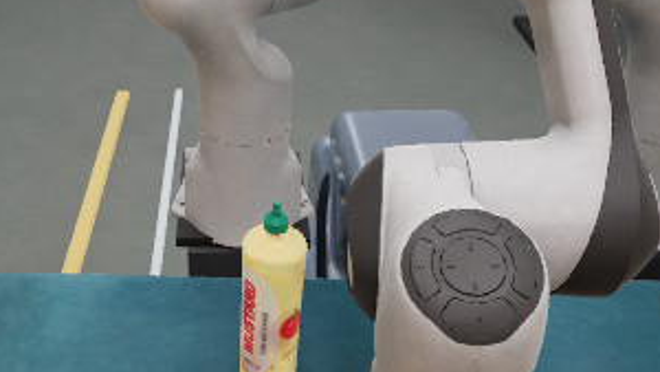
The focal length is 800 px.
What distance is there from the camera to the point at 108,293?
2.998 ft

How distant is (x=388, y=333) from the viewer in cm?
43.3

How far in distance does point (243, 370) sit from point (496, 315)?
44.9 centimetres

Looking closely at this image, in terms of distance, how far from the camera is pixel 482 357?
1.322ft

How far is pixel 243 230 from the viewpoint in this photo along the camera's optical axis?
0.987 meters

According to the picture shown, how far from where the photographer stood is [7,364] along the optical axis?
809mm

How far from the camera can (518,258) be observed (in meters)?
0.412

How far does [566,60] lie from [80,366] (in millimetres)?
578

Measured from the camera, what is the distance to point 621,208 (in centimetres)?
48.0

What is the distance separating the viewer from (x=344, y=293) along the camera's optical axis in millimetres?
954

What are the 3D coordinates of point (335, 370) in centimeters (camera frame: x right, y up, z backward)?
(0.4, -19.7, -85.3)

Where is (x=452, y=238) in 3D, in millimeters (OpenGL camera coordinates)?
(60, -27, -418)

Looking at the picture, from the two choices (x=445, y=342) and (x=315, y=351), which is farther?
(x=315, y=351)

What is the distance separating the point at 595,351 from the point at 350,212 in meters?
0.528

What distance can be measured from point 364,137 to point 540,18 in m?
0.680
